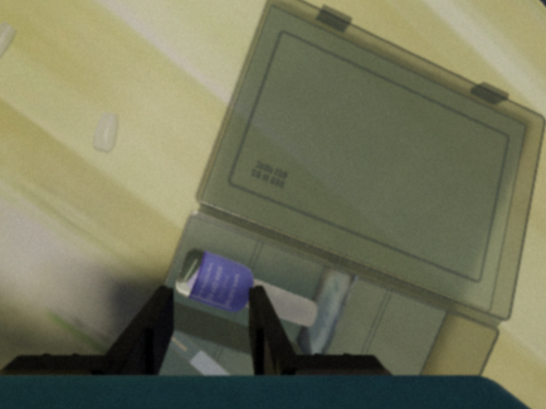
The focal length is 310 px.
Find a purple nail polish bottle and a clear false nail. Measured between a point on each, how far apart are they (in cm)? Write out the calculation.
Purple nail polish bottle: at (225, 283), depth ≈ 16.9 cm
Clear false nail: at (4, 34), depth ≈ 17.4 cm
Gap in the image plane ≈ 18.9 cm
Depth gap = 17.4 - 16.9 = 0.5 cm
Distance = sqrt(gap in the image plane^2 + depth gap^2) = sqrt(18.9^2 + 0.5^2) = 18.9 cm
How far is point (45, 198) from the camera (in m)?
0.186
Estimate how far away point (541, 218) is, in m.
0.218
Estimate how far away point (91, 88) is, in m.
0.183
